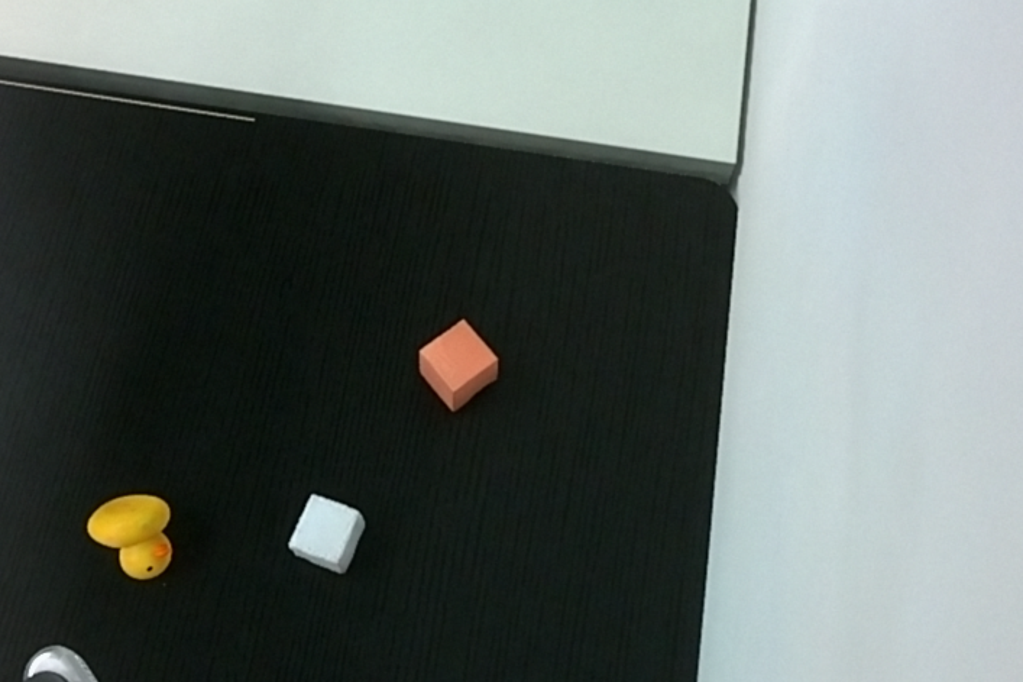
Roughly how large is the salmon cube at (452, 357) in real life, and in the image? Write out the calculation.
Real size ≈ 4.3 cm
Edges: (437, 338), (478, 390)
Size in the image = √((478 - 437)² + (390 - 338)²) = 66 px
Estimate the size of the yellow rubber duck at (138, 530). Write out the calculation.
Real size ≈ 5.1 cm
Edges: (110, 501), (169, 562)
Size in the image = √((169 - 110)² + (562 - 501)²) = 85 px
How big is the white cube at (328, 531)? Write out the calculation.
Real size ≈ 3.9 cm
Edges: (315, 563), (341, 504)
Size in the image = √((341 - 315)² + (563 - 504)²) = 64 px
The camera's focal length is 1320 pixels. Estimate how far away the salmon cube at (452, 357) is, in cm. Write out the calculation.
Distance = focal length · real size / size in the image = 1320 · 4.3 / 66 = 86.0 cm
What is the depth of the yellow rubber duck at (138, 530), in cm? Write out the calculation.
Distance = focal length · real size / size in the image = 1320 · 5.1 / 85 = 79.2 cm
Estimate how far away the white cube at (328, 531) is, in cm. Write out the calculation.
Distance = focal length · real size / size in the image = 1320 · 3.9 / 64 = 80.4 cm
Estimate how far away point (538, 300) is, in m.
0.858
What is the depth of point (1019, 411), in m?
0.331
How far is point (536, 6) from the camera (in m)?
0.946
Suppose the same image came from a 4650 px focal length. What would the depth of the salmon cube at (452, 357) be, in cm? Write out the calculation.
Distance = focal length · real size / size in the image = 4650 · 4.3 / 66 = 303.0 cm
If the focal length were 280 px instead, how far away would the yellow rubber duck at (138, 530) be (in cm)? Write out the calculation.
Distance = focal length · real size / size in the image = 280 · 5.1 / 85 = 16.8 cm
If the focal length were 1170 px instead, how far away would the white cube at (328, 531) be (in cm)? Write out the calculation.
Distance = focal length · real size / size in the image = 1170 · 3.9 / 64 = 71.3 cm
